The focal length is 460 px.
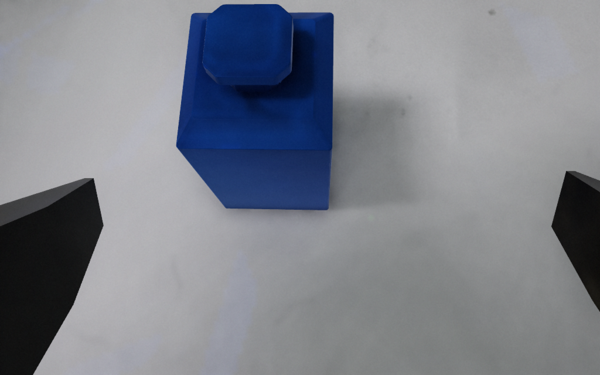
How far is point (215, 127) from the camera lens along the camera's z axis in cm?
12.9

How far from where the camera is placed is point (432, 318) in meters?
0.182

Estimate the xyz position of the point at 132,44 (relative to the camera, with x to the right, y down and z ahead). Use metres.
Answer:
(-0.081, -0.070, 0.225)

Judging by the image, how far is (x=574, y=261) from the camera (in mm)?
79

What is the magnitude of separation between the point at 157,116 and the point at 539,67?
17.7cm

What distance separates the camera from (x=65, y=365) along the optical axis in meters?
0.183

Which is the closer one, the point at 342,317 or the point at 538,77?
the point at 342,317

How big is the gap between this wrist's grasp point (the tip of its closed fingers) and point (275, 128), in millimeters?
51

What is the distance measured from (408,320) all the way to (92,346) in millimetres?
126

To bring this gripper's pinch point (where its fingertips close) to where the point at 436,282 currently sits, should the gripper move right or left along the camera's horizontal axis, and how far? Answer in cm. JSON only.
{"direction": "right", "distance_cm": 5.0}

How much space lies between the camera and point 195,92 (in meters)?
0.130

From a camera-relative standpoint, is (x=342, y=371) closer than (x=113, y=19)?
Yes

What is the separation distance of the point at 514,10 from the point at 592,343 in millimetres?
151

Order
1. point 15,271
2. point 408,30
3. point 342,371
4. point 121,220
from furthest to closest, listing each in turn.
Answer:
point 408,30, point 121,220, point 342,371, point 15,271

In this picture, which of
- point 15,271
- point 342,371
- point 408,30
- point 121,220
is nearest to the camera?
point 15,271

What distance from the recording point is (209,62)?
4.64 inches

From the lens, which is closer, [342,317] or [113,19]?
[342,317]

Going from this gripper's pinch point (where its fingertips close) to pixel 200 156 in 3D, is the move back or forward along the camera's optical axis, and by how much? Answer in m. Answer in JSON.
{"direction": "forward", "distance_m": 0.054}

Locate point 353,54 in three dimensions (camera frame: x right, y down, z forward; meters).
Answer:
(0.025, -0.063, 0.217)

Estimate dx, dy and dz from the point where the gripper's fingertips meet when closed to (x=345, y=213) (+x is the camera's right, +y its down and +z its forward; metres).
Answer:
(0.014, 0.006, 0.112)

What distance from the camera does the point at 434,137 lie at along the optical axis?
8.02 inches

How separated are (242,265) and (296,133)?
8.2 centimetres

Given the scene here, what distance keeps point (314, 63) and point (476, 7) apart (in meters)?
0.131

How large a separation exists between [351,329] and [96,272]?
0.108 m

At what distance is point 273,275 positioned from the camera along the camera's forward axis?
0.621ft

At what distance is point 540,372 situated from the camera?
0.174 m

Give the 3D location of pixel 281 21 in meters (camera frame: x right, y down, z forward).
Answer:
(-0.005, -0.043, 0.120)
